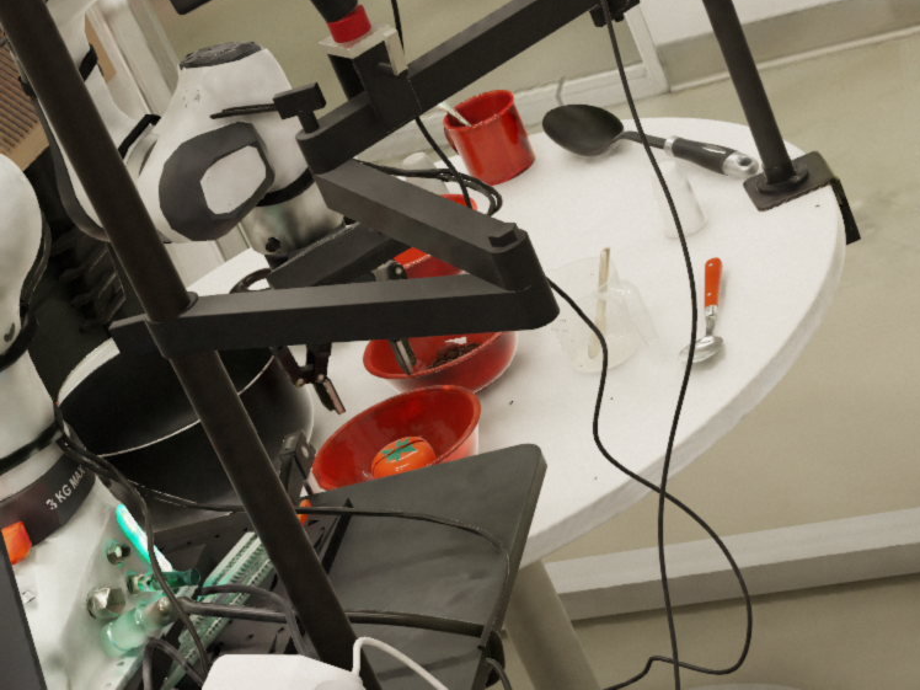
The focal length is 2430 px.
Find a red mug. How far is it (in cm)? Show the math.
Pixel: (496, 153)
Endpoints: (455, 151), (523, 126)
Apparent size = sqrt((523 - 455)**2 + (151 - 126)**2) = 72 px
True size ~ 8.3 cm
Depth = focal length * true size / apparent size = 2430 * 8.3 / 72 = 280.1 cm
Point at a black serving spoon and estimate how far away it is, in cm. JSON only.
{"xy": [603, 130], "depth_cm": 273.7}
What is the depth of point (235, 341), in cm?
142.1
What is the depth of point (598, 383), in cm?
225.0
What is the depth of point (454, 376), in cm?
228.0
